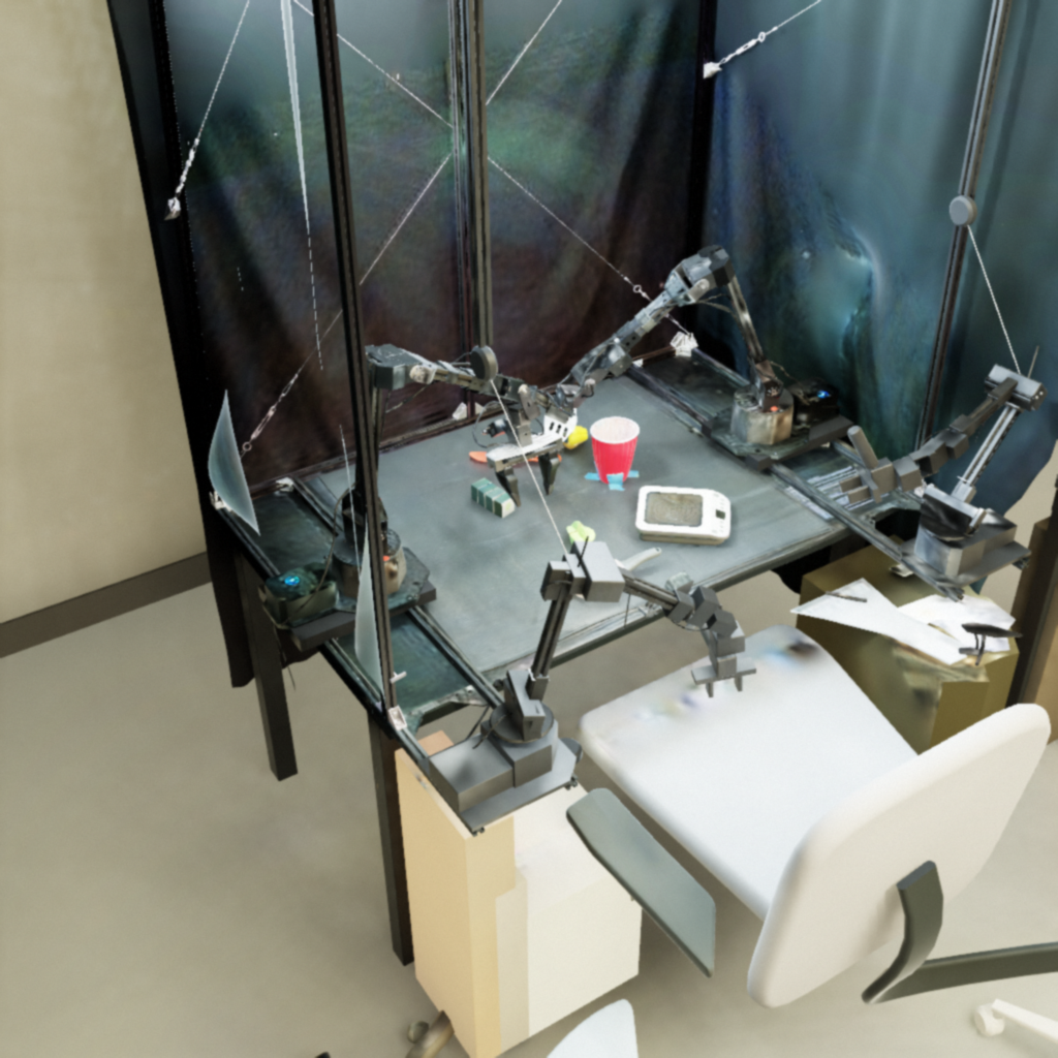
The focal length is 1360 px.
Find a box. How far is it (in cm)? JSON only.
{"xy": [516, 1020], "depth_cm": 256.0}
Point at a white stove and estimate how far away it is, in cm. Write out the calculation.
Position in the image: (690, 509)
Opposite edges: (636, 513), (730, 518)
Size in the image = sqrt((730 - 636)^2 + (518 - 513)^2) = 94 px
Real size: about 18.4 cm
Distance from the camera = focal length * real size / size in the image = 1360 * 18.4 / 94 = 266.2 cm
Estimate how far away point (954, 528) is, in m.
2.491
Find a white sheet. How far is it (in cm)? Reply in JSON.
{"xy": [925, 634], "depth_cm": 263.7}
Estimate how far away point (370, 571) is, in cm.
198.0
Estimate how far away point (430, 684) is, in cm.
232.0
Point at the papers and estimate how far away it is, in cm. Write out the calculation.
Position in the image: (945, 610)
Opposite edges: (900, 611), (967, 606)
Size in the image = sqrt((967 - 900)^2 + (611 - 606)^2) = 67 px
Real size: about 13.4 cm
Distance from the camera = focal length * real size / size in the image = 1360 * 13.4 / 67 = 272.0 cm
